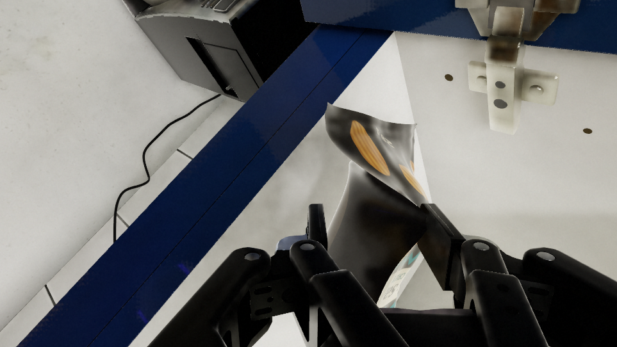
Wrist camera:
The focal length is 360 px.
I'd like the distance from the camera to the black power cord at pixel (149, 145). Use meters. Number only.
0.781

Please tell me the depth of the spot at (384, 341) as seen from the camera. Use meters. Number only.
0.076

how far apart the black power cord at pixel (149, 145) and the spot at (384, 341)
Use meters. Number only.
0.800

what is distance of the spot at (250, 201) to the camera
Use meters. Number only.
0.213

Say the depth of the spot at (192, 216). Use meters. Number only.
0.223

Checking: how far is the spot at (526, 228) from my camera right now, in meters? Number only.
0.350

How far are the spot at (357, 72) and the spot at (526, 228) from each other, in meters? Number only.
0.240

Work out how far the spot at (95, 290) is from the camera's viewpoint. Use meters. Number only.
0.216

